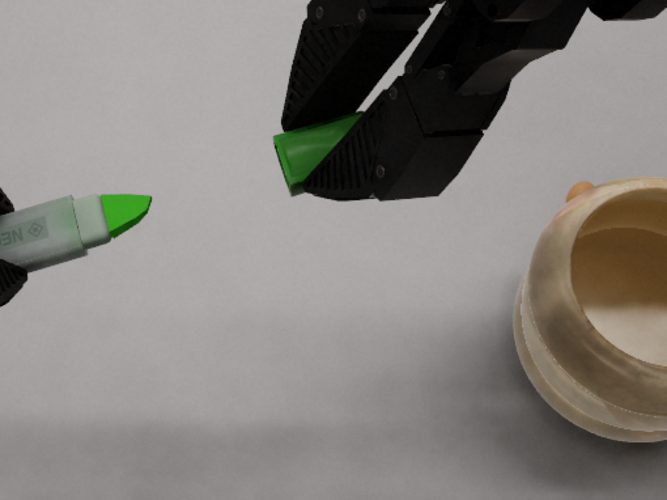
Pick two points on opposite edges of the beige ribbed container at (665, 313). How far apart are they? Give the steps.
Actual size: about 12.3 cm
Edges: (623, 178), (623, 441)
Apparent size = 441 - 178 = 263 px
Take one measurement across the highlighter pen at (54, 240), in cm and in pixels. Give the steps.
Actual size: about 2.4 cm
Edges: (44, 203), (61, 262)
Apparent size = sqrt((61 - 44)^2 + (262 - 203)^2) = 61 px
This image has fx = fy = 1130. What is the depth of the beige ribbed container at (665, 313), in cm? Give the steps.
Depth = focal length * actual size / apparent size = 1130 * 12.3 / 263 = 52.8 cm
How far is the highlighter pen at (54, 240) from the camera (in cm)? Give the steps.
Depth = focal length * actual size / apparent size = 1130 * 2.4 / 61 = 44.5 cm
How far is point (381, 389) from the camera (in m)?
0.56
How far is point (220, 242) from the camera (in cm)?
60.8
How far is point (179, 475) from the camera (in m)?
0.56
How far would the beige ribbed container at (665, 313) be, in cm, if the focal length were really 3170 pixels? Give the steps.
Depth = focal length * actual size / apparent size = 3170 * 12.3 / 263 = 148.3 cm
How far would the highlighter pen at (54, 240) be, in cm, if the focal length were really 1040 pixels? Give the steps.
Depth = focal length * actual size / apparent size = 1040 * 2.4 / 61 = 40.9 cm
